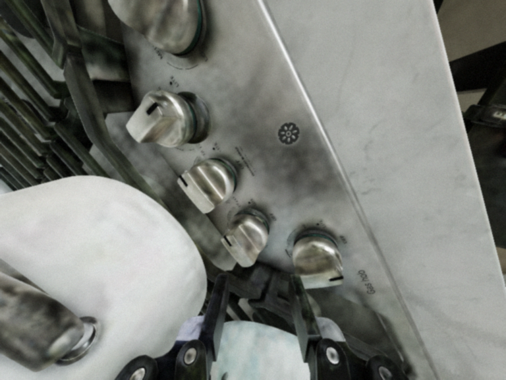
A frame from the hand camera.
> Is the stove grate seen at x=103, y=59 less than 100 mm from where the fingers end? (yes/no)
no
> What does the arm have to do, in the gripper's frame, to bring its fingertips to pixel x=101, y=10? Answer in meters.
The hand-frame displacement from the fingertips to pixel x=101, y=10 is 0.157 m to the left, 0.217 m up and 0.126 m forward.
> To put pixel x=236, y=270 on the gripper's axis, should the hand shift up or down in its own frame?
For pointing at pixel x=236, y=270, the required vertical shift in gripper coordinates is down.
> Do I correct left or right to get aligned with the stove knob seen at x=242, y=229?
I'd say left.
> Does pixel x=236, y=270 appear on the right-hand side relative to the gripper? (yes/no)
no
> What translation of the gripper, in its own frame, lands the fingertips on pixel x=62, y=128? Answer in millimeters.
Move 197 mm to the left, 106 mm up and 85 mm forward.
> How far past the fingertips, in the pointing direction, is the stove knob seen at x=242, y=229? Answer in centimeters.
3.6 cm.
